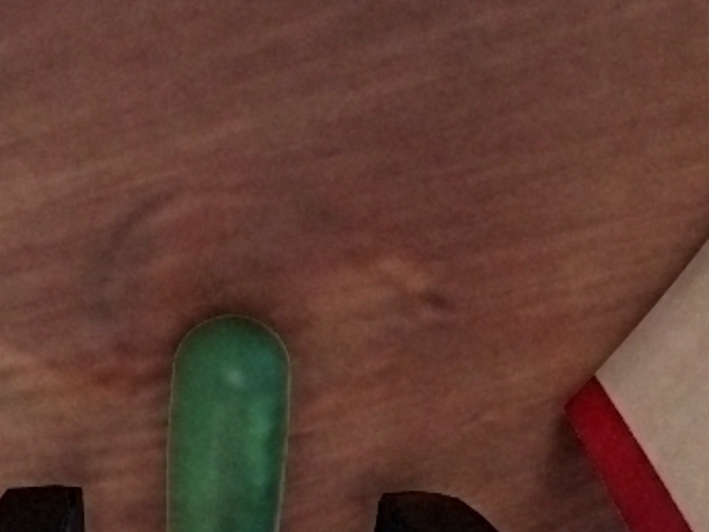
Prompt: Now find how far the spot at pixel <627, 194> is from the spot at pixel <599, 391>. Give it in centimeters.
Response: 4 centimeters

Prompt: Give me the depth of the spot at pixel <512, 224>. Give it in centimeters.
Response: 12 centimeters

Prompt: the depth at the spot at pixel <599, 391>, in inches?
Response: 6 inches

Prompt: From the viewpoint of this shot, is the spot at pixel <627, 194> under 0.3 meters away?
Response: yep

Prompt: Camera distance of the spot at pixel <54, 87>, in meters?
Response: 0.10 meters

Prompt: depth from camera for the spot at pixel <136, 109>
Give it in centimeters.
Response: 10 centimeters

